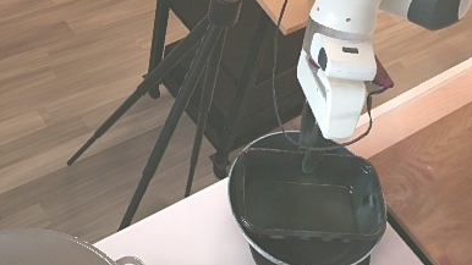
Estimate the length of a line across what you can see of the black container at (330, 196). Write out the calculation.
Real size ~ 22.2 cm
Edges: (236, 191), (383, 199)
Size in pixels = sqrt((383 - 236)**2 + (199 - 191)**2) = 147 px
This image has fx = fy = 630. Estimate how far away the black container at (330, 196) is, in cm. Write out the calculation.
Depth = focal length * real size / size in pixels = 630 * 22.2 / 147 = 95.1 cm
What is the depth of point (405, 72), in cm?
253.4
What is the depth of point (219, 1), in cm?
110.7
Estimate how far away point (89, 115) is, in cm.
212.6
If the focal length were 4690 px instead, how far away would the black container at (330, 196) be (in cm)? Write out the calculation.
Depth = focal length * real size / size in pixels = 4690 * 22.2 / 147 = 708.3 cm
